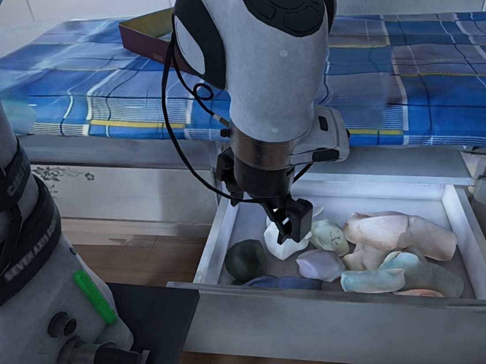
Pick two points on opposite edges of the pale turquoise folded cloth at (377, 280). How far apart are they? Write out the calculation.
True span ≈ 9.6 cm
Edges: (340, 283), (404, 279)
Apparent span = sqrt((404 - 340)^2 + (283 - 279)^2) = 64 px
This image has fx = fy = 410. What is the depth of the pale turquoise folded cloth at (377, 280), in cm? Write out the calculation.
Distance from the camera = focal length * true span / apparent span = 410 * 9.6 / 64 = 61.5 cm
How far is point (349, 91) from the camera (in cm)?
68.8
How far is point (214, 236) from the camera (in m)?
0.681
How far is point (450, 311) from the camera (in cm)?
51.5
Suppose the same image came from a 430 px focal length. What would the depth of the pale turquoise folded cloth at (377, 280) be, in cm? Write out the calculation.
Distance from the camera = focal length * true span / apparent span = 430 * 9.6 / 64 = 64.5 cm
